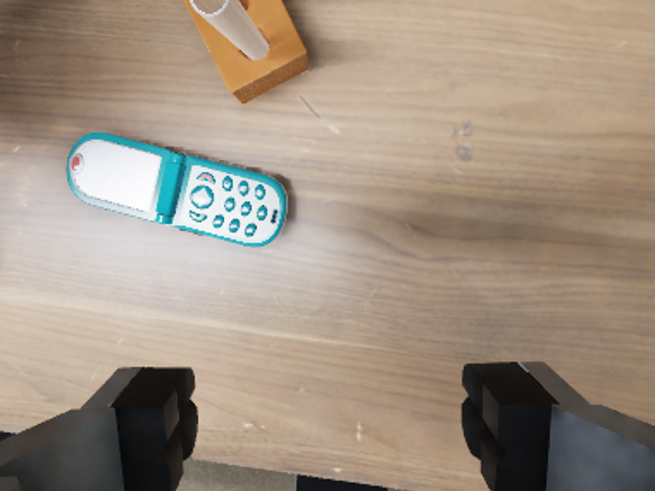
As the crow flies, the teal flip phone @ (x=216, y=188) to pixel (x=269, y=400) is 16.6 cm.
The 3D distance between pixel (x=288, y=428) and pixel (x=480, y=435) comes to 27.6 cm.
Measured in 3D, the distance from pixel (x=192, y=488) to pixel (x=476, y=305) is 129.2 cm.
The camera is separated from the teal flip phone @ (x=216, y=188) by 28.8 cm.
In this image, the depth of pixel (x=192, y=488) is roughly 128.8 cm.
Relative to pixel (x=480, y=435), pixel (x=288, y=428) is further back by 24.9 cm.
